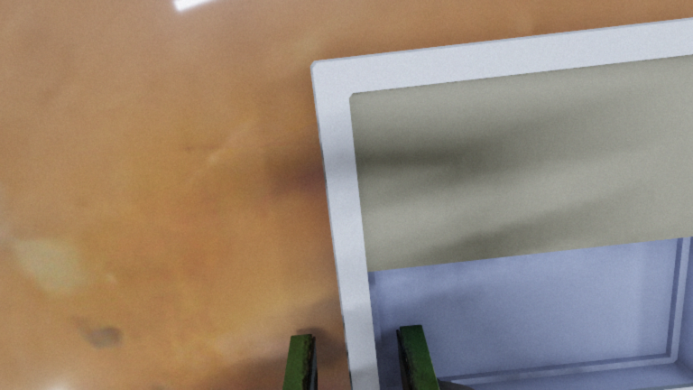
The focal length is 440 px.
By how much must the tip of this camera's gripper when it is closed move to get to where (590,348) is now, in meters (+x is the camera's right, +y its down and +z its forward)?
(0.081, -0.003, 0.001)

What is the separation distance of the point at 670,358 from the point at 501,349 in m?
0.058

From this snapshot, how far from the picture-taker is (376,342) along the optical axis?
0.148m

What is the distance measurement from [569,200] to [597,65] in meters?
0.037

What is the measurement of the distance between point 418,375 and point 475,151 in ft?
0.211

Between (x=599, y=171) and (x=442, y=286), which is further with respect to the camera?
(x=442, y=286)

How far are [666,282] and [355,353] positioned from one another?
0.106 metres

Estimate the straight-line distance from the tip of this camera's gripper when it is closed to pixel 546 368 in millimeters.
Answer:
66

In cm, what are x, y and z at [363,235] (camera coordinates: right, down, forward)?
(0.5, 1.1, 12.5)

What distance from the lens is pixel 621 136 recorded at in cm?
12.1

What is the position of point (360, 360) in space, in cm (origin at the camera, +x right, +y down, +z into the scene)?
(0.4, 5.1, 13.7)

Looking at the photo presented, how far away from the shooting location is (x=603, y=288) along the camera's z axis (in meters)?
0.147

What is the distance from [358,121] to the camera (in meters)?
0.118

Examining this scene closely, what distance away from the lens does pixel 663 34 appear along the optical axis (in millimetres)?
112

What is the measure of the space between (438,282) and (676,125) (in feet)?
0.263

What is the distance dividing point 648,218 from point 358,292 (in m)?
0.086

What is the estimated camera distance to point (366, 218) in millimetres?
126

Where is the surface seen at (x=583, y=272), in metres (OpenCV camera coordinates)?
(0.078, 0.025, 0.145)

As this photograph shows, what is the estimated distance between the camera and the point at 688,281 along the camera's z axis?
143 millimetres

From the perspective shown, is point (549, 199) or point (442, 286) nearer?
point (549, 199)

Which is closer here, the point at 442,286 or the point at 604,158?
the point at 604,158

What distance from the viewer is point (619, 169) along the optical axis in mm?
123

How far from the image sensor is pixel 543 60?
0.372ft

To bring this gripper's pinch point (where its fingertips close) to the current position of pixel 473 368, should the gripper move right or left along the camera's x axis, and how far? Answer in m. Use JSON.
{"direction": "right", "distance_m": 0.040}
